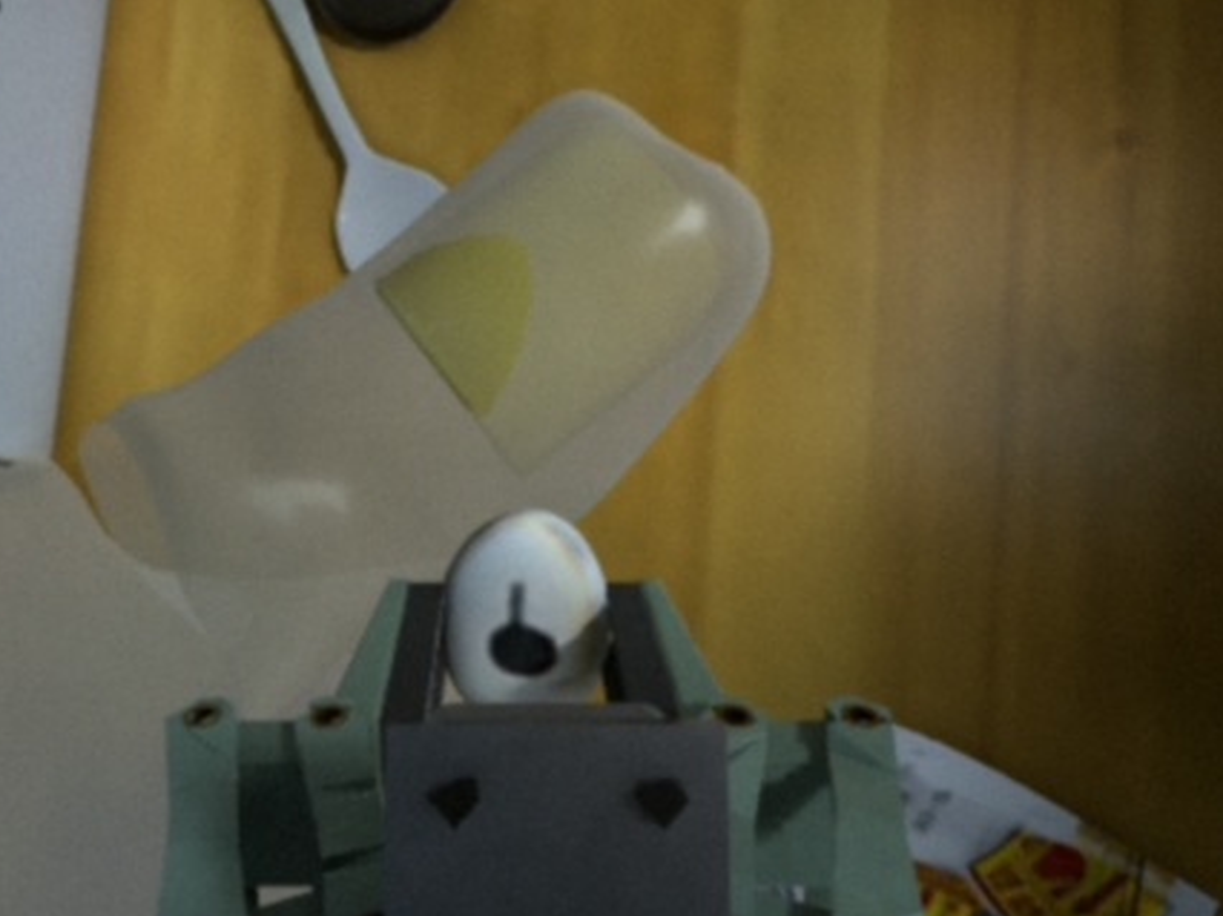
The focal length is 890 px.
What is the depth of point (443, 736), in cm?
7.0
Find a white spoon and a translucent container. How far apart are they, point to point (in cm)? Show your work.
White spoon: pixel (380, 199), depth ≈ 31.6 cm
Translucent container: pixel (343, 400), depth ≈ 24.2 cm
Gap in the image plane ≈ 7.7 cm
Depth gap = 31.6 - 24.2 = 7.4 cm
Total distance = √(gap in the image plane² + depth gap²) = √(7.7² + 7.4²) = 10.7 cm
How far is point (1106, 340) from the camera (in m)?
0.30
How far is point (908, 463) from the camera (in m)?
0.30
